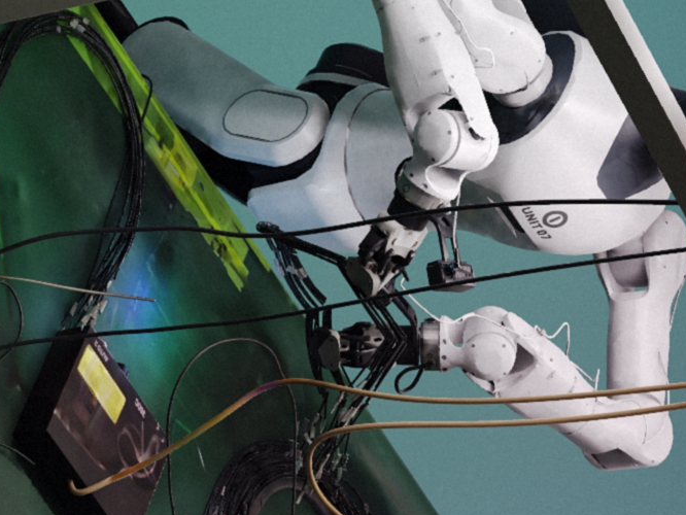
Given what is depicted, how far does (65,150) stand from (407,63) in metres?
0.513

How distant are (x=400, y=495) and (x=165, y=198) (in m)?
0.776

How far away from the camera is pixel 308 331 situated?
4.370 metres

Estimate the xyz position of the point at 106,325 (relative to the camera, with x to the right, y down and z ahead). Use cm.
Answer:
(-32.8, 9.5, 425.6)

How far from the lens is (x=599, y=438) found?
4.460 m

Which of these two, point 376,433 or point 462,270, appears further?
point 376,433

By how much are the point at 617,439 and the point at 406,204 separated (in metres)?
0.607

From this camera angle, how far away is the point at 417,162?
4.047 meters

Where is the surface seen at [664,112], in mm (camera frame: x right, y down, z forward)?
(355, -159, 3377)

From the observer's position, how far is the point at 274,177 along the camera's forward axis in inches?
183.77

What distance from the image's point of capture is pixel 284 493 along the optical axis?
4626mm

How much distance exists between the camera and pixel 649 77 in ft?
10.994

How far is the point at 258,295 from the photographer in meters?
4.638

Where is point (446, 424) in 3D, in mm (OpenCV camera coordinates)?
(131, 211, 3874)

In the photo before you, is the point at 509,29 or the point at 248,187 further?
the point at 248,187

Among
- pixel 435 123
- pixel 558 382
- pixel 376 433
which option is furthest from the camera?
pixel 376 433

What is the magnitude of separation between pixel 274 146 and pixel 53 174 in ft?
1.722

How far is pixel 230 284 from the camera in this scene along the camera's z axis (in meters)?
4.571

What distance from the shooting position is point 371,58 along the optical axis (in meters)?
4.772

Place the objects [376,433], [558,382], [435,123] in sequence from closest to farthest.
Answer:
1. [435,123]
2. [558,382]
3. [376,433]

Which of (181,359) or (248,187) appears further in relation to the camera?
(248,187)

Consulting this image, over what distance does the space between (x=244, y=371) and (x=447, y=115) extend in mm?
716

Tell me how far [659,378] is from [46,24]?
1.060 metres
